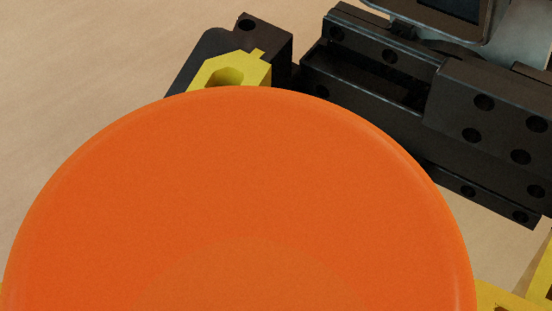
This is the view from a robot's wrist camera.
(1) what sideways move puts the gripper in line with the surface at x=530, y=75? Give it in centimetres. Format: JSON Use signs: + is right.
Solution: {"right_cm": 8.2}
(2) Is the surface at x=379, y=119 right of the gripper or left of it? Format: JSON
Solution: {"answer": "right"}
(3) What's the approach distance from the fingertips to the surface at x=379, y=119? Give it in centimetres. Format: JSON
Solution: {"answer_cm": 11.5}
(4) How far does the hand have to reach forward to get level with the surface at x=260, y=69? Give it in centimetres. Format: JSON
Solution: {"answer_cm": 10.6}
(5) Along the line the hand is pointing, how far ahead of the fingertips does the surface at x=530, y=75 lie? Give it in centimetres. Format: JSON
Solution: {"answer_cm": 10.0}
